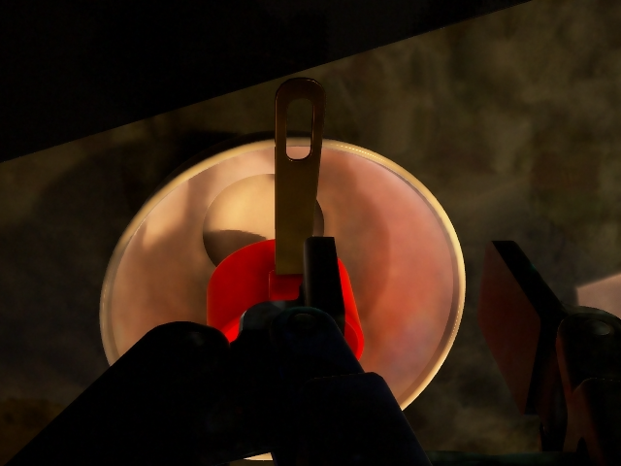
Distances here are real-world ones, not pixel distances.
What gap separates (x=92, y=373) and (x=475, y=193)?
172mm

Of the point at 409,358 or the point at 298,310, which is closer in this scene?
the point at 298,310

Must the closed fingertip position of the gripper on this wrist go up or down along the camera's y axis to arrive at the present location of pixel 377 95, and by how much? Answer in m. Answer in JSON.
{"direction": "up", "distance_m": 0.062}

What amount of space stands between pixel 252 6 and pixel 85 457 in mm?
190

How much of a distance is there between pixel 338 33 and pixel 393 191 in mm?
60

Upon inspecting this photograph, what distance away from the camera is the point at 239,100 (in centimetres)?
26.6

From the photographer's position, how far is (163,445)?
0.406ft

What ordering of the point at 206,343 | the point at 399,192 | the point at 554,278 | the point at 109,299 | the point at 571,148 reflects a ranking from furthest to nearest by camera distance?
the point at 554,278, the point at 571,148, the point at 399,192, the point at 109,299, the point at 206,343

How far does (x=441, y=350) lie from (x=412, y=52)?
10.8cm

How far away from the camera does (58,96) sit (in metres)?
0.250

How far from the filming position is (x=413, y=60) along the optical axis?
0.891 ft

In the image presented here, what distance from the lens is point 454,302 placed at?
23.9 cm

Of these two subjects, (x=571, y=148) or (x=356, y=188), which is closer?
(x=356, y=188)

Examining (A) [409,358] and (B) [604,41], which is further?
(B) [604,41]

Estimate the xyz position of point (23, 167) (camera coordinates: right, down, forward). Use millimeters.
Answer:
(-102, -23, 261)

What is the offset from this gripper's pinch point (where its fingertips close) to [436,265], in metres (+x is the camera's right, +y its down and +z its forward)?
(0.020, 0.000, 0.073)

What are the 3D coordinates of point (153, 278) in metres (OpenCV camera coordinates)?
(-0.055, 0.016, 0.259)

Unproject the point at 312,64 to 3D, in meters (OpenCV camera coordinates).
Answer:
(0.001, -0.060, 0.262)

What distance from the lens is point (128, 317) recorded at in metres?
0.239

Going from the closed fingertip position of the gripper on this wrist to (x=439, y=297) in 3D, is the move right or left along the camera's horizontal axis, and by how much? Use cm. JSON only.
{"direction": "right", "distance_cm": 2.1}

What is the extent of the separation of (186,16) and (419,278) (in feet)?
0.391

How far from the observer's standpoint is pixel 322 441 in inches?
3.64

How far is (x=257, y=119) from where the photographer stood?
10.62 inches

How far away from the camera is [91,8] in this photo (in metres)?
0.240

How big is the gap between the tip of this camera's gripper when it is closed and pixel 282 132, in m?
0.056

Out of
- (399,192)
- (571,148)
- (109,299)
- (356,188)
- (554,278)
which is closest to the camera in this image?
(109,299)

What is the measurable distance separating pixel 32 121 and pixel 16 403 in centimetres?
12.0
